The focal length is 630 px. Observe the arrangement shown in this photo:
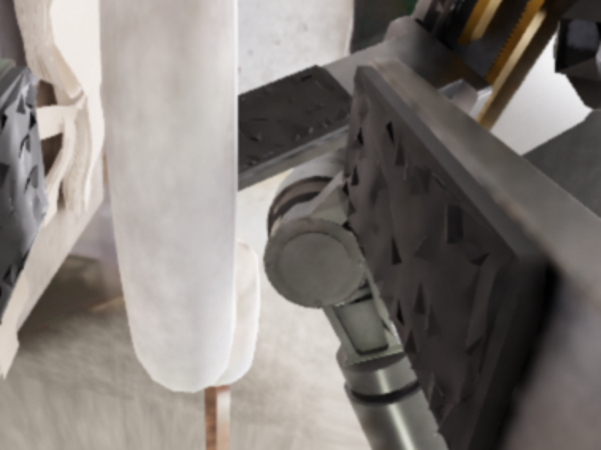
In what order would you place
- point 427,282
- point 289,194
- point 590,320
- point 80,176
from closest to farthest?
point 590,320, point 427,282, point 289,194, point 80,176

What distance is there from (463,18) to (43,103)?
0.366m

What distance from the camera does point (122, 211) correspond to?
70 mm

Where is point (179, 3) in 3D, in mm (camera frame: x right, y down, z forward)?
(-12, -22, 62)

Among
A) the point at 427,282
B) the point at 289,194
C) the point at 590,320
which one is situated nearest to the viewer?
the point at 590,320

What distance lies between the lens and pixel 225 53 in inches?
2.60

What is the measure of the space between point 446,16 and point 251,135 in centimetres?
7.9

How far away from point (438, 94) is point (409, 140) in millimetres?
12

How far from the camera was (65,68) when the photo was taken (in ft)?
1.337

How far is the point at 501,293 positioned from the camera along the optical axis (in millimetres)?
49

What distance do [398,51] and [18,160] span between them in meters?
0.139

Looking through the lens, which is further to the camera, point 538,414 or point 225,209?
point 225,209

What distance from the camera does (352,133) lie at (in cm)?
9.1

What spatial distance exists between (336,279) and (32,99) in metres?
0.326

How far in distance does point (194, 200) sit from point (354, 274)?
0.334 meters

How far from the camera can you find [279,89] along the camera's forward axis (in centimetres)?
16.7

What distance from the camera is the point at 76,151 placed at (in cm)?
49.8

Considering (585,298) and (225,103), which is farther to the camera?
(225,103)

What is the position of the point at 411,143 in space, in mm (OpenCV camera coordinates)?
(11, -8, 67)

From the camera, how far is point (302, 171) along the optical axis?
0.452 metres

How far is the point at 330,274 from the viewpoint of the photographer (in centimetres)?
39.7

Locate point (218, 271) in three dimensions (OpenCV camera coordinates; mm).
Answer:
(-10, 6, 75)

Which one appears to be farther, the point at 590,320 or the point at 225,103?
the point at 225,103
